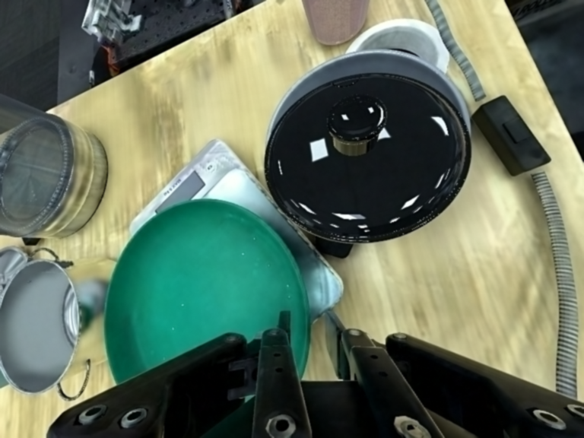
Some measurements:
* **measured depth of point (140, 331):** 195mm
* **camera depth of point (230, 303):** 178mm
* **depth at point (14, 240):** 309mm
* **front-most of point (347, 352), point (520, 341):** Point (347, 352)
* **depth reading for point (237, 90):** 239mm
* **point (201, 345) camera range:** 84mm
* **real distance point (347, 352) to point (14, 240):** 488mm
